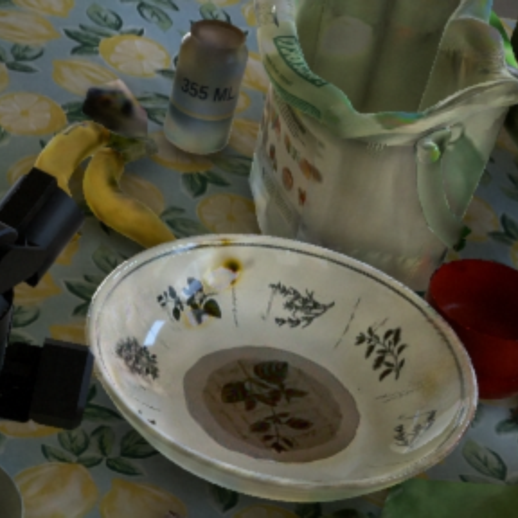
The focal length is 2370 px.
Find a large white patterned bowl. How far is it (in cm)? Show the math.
Position in the image: (324, 394)
Opposite edges: (86, 321), (472, 417)
Apparent span = sqrt((472 - 86)**2 + (417 - 321)**2) = 398 px
True span ~ 32.8 cm
Depth = focal length * true span / apparent span = 2370 * 32.8 / 398 = 195.3 cm
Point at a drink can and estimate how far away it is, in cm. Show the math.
Position in the image: (204, 112)
Opposite edges: (191, 152), (221, 19)
Apparent span = sqrt((221 - 191)**2 + (152 - 19)**2) = 136 px
True span ~ 13.1 cm
Depth = focal length * true span / apparent span = 2370 * 13.1 / 136 = 228.3 cm
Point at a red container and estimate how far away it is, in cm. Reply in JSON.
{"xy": [511, 321], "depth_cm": 215.2}
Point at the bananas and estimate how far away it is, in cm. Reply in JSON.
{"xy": [128, 222], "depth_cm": 214.0}
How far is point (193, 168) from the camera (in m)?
2.292
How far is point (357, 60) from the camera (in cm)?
223.9
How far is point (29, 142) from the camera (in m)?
2.269
